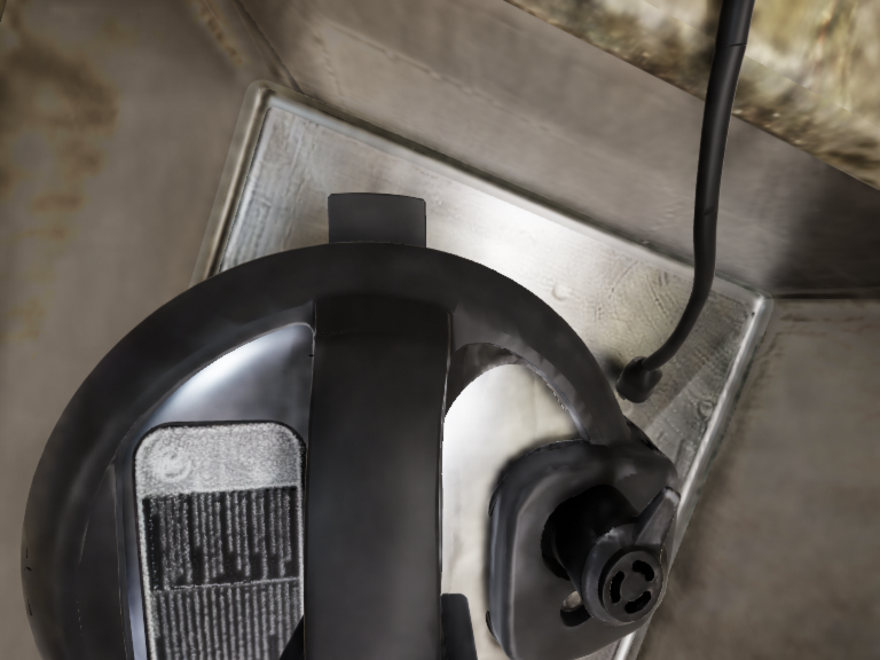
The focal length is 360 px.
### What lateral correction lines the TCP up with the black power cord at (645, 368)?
Right: 142 millimetres.

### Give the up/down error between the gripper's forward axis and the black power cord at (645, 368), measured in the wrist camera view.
Up: 65 millimetres.

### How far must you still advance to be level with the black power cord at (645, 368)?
123 millimetres.

